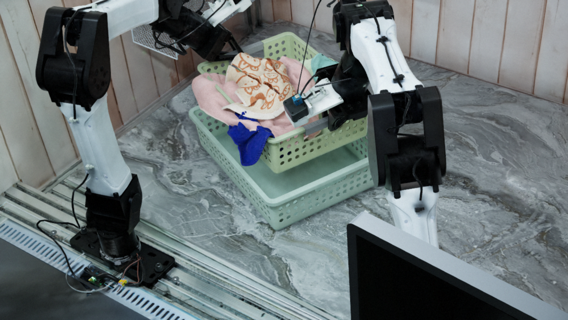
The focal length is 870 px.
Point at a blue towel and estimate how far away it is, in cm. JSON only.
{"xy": [247, 147], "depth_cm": 147.2}
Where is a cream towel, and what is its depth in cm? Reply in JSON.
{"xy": [258, 78], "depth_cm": 152.2}
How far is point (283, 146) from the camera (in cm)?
145.5
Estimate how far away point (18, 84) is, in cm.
163.5
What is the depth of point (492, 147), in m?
1.67
